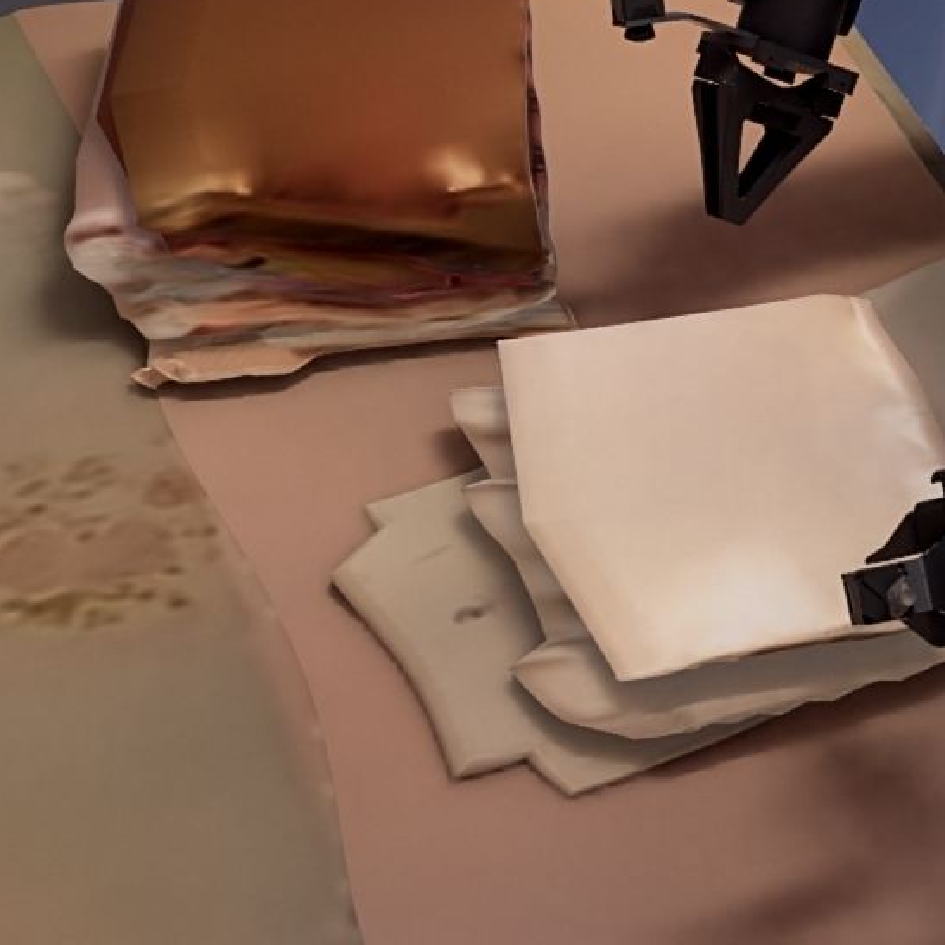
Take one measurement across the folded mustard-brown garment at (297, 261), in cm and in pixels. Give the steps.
Real size ≈ 19.0 cm
Edges: (165, 243), (474, 287)
Size in pixels = √((474 − 165)² + (287 − 243)²) = 312 px
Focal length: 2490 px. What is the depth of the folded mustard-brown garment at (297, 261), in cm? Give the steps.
Depth = focal length × real size ÷ size in pixels = 2490 × 19.0 ÷ 312 = 151.6 cm
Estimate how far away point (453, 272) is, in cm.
152.8
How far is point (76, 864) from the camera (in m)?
1.279
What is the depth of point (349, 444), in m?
1.487
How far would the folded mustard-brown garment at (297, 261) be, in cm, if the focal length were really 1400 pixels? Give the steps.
Depth = focal length × real size ÷ size in pixels = 1400 × 19.0 ÷ 312 = 85.3 cm
